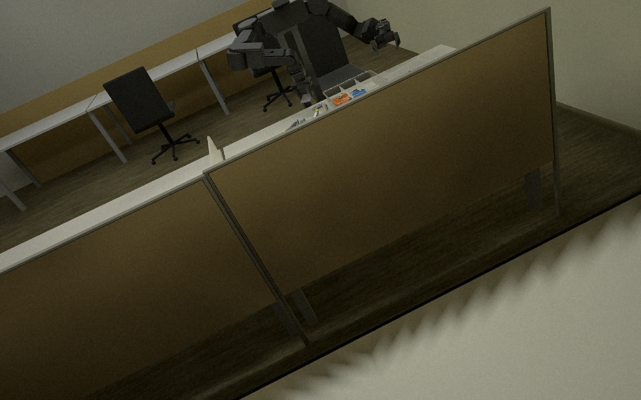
**Question:** Please identify which of pixel (104,374) and pixel (160,385) is nearest the camera.
**Answer:** pixel (104,374)

**Question:** In this picture, how far from the camera is pixel (445,228), in cm? Number only.
**Answer:** 230

**Question:** how far away is pixel (467,146) from the camera in this shot
Answer in cm. Number only.
**Answer:** 175

**Question:** Which of these is closer to the viewer: pixel (285,234) or pixel (409,288)?
**Answer:** pixel (285,234)

**Question:** I need to know: is pixel (330,239) over 350 centimetres from the camera?
**Answer:** Nope

